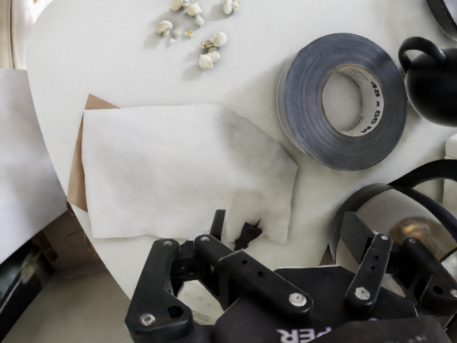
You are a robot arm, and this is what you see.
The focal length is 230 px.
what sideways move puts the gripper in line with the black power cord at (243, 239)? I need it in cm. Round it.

left 3 centimetres

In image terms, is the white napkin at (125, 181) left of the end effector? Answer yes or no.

yes

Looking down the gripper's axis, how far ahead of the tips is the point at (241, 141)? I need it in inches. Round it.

approximately 4 inches

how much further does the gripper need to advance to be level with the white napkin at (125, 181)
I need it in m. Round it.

approximately 0.10 metres

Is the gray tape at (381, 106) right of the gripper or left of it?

right

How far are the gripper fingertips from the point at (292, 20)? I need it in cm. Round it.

approximately 23 centimetres

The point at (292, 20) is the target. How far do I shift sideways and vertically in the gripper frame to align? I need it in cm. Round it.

right 3 centimetres / up 19 centimetres

